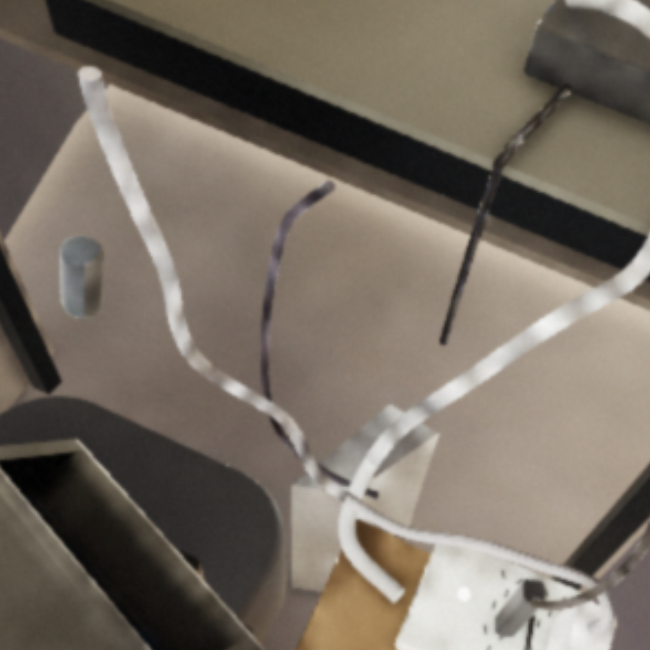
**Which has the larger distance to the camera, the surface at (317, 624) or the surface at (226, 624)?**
The surface at (317, 624) is further.

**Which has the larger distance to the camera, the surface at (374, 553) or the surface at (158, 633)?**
The surface at (374, 553) is further.

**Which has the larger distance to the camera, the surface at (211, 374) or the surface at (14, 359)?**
The surface at (14, 359) is further.

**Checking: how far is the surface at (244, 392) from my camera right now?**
About 46.5 cm.

